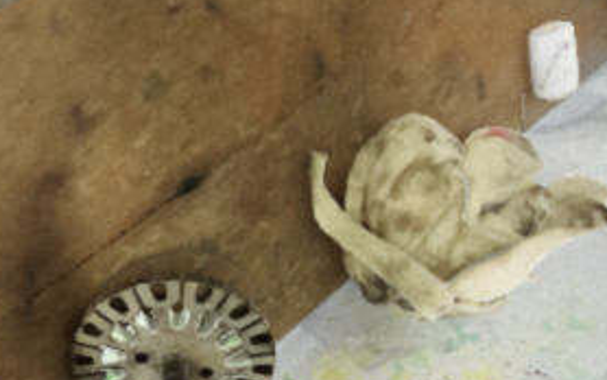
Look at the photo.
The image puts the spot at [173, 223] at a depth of 0.292 m.
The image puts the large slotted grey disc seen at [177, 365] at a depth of 0.260 m.
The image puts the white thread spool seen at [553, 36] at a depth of 0.512 m.
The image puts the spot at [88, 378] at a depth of 0.254 m.
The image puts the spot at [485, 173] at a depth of 0.391 m.
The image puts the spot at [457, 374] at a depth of 0.433 m.
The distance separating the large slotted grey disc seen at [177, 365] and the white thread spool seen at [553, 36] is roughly 0.465 m.
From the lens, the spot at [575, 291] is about 0.490 m away.
